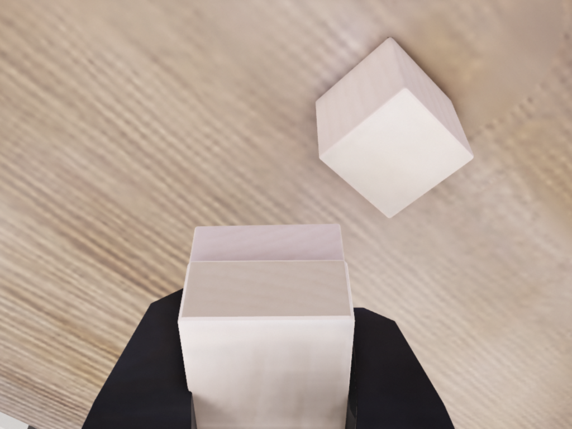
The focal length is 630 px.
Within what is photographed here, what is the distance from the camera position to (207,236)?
0.125 metres

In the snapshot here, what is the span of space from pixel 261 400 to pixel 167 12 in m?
0.109

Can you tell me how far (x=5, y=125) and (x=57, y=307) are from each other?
0.080 m

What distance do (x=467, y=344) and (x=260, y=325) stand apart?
0.569 ft

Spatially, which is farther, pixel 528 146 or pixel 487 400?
pixel 487 400

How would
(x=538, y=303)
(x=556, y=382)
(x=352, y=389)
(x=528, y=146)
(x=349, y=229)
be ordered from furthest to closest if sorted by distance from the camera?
(x=556, y=382), (x=538, y=303), (x=349, y=229), (x=528, y=146), (x=352, y=389)

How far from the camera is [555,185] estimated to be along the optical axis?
0.675 feet

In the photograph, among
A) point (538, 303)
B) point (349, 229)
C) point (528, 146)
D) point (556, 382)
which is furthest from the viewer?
point (556, 382)

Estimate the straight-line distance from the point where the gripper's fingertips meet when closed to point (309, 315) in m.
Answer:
0.044

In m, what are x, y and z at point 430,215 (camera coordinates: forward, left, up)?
(0.214, -0.049, 0.000)

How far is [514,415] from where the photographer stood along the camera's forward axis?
0.283 metres

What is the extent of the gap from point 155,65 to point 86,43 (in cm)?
1.9

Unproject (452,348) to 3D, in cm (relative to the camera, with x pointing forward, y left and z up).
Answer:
(25.6, -6.7, -5.4)

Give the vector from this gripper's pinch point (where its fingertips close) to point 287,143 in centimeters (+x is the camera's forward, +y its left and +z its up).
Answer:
(5.2, -0.4, 4.8)

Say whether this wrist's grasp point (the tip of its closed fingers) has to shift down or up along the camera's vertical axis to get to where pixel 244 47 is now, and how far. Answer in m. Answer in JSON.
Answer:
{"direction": "up", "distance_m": 0.072}

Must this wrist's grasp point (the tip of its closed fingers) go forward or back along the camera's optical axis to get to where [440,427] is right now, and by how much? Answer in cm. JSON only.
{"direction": "back", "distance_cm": 3.8}

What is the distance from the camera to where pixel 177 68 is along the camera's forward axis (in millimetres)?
181

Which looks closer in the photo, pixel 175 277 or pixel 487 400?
pixel 175 277

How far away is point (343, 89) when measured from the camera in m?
0.176

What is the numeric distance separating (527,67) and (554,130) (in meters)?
0.024

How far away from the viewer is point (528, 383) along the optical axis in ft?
0.883

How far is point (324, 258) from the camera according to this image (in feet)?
0.391

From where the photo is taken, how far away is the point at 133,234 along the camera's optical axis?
22.0 centimetres

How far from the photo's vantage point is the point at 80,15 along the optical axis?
17.2 cm

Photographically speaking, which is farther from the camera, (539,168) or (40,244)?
(40,244)

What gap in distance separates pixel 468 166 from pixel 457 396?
12.0 centimetres

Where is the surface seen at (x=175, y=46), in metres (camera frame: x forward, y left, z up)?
(0.177, 0.031, 0.047)
